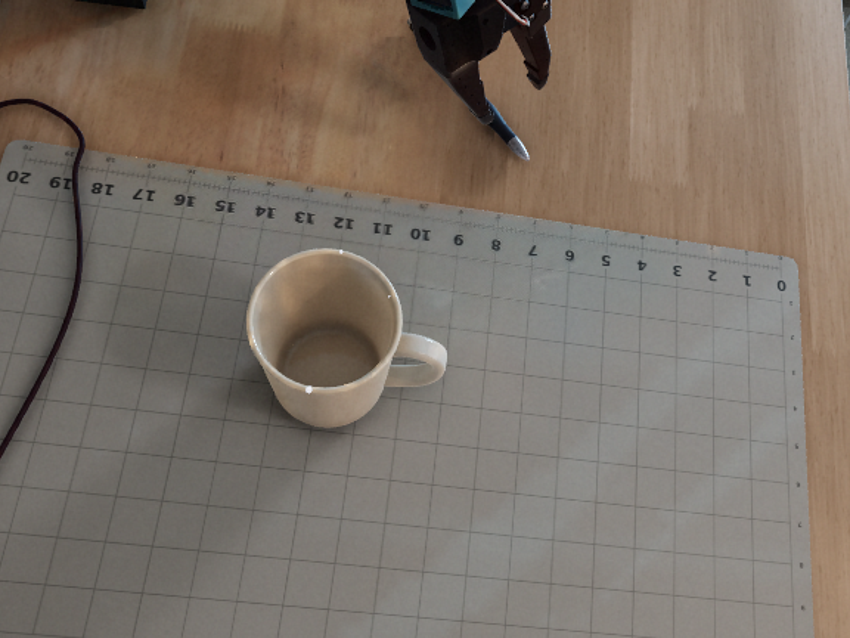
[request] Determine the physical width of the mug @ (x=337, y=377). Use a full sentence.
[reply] To grasp the mug @ (x=337, y=377), the gripper must open about 3.0 in.
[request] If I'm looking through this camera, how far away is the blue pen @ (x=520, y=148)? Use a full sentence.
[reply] Looking through the camera, the blue pen @ (x=520, y=148) is about 24.8 in away.
